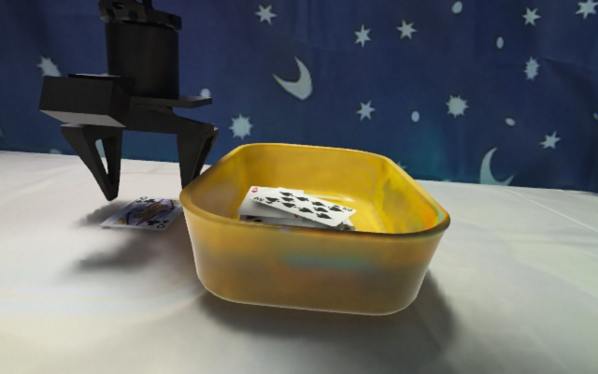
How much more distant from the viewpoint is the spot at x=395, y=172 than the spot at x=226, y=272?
138 mm
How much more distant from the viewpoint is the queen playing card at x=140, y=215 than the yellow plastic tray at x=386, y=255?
151 mm
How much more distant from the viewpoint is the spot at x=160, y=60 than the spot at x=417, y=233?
105 mm
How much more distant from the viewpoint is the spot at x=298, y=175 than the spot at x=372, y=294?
226 mm
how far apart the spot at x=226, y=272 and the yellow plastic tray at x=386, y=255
87 mm
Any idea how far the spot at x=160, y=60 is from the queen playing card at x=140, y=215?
143 mm
